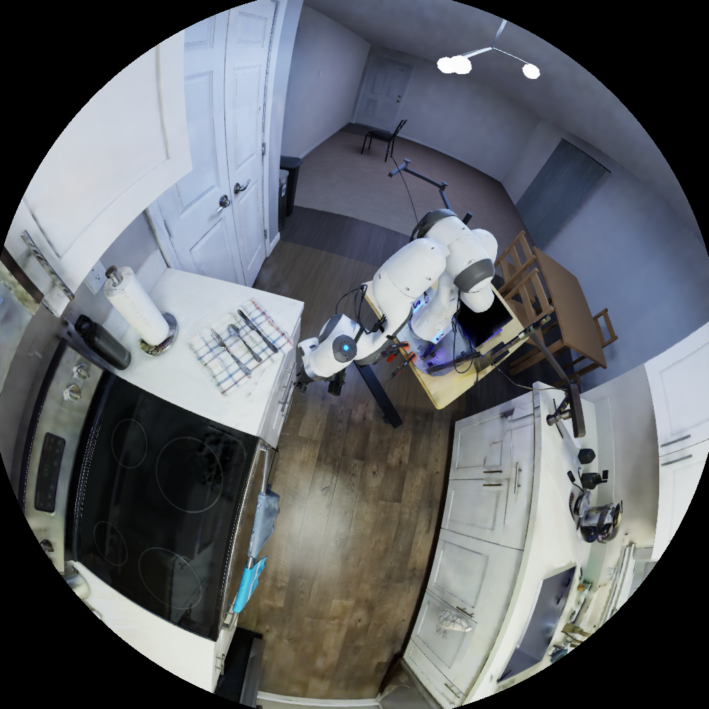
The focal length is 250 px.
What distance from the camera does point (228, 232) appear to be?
1213 mm

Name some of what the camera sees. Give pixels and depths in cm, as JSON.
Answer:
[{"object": "white pantry door", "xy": [250, 218], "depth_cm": 142.8}, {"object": "dining table", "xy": [565, 329], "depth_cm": 151.3}]

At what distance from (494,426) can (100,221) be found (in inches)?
67.84

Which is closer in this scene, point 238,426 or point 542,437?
point 238,426

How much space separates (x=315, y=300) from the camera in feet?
6.561

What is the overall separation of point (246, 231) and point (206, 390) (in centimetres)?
122.4

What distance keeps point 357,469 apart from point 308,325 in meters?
1.095

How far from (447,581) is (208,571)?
1331 mm

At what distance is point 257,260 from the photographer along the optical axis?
1.846m

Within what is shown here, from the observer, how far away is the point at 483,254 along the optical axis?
468mm

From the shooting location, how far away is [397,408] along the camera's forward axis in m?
1.762

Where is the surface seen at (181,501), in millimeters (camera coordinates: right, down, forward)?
(-496, 423, 522)

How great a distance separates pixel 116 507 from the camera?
434 mm

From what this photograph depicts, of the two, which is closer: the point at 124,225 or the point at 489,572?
the point at 124,225

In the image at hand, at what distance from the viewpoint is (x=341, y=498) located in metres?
1.420

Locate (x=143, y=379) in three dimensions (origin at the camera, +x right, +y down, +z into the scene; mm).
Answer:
(-695, 81, 629)

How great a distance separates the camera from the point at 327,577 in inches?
45.76

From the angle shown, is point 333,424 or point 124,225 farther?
point 333,424
